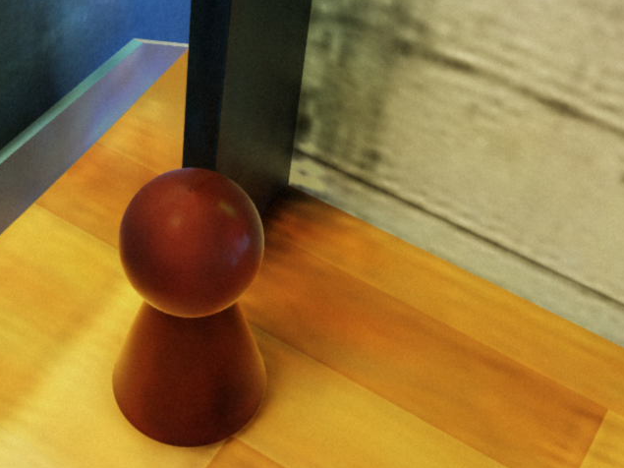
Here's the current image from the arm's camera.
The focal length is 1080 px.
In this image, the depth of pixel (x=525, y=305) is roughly 298 mm.
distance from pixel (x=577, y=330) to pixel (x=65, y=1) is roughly 218 mm
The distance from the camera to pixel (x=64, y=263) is 291 mm.
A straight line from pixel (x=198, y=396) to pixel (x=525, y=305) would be 99 mm long.
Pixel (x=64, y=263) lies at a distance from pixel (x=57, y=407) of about 45 mm.
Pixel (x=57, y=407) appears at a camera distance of 263 mm.
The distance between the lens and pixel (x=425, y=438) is 268 mm.
